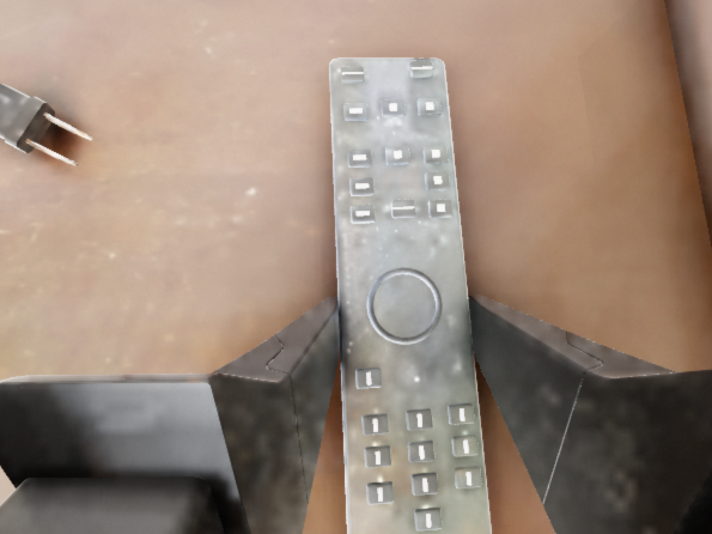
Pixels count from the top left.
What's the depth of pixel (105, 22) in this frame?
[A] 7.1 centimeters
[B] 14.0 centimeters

[B]

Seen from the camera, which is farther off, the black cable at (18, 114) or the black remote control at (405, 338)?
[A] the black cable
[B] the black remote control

[A]

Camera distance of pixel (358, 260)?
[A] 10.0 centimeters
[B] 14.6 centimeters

[A]

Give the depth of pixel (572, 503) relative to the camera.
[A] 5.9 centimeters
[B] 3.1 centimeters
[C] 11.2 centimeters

[A]

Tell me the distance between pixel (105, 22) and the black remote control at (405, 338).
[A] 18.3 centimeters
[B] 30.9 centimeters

[A]

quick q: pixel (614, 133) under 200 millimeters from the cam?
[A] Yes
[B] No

[A]

